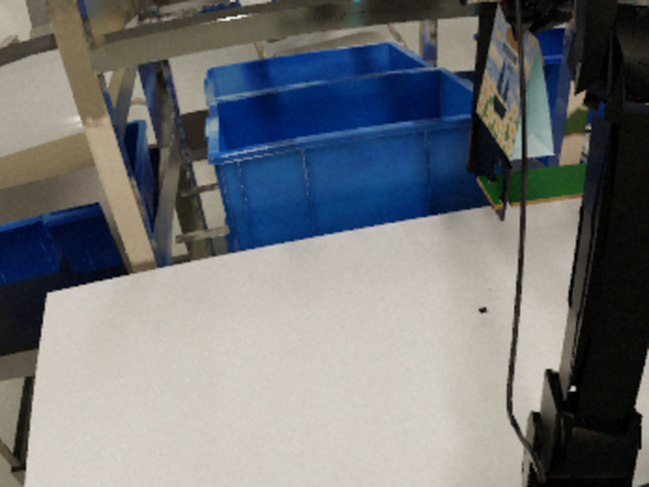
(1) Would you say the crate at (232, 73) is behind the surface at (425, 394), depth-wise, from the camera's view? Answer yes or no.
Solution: Yes.
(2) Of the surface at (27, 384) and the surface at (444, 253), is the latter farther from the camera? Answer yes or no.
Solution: No.
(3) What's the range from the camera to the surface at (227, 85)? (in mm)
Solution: 1607 millimeters.
